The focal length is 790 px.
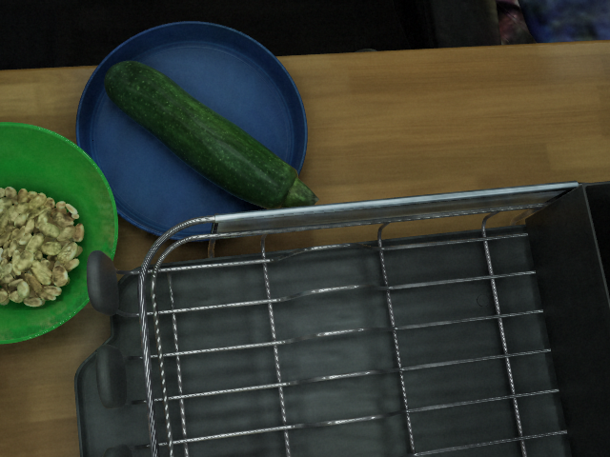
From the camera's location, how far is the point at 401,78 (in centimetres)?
69.5

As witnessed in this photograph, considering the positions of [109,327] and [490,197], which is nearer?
[490,197]

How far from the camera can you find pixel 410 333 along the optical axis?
23.95 inches

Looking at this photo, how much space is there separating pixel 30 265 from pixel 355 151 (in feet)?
0.918

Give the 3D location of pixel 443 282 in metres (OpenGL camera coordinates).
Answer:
(0.106, -0.041, -0.603)

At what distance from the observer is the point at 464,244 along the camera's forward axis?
24.79 inches

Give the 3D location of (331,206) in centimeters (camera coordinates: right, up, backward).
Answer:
(1.8, 1.5, -52.8)

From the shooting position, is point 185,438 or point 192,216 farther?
point 192,216

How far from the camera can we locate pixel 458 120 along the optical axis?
2.279 feet

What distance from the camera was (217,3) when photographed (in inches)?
59.49

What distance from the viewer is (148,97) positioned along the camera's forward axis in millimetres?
604

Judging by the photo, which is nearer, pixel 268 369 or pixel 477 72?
pixel 268 369

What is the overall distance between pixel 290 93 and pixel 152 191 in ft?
0.464

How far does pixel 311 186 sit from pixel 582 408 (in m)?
0.270

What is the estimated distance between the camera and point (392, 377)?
60.0 cm

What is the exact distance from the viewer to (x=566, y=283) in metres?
0.561

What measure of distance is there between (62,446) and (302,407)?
0.594 ft
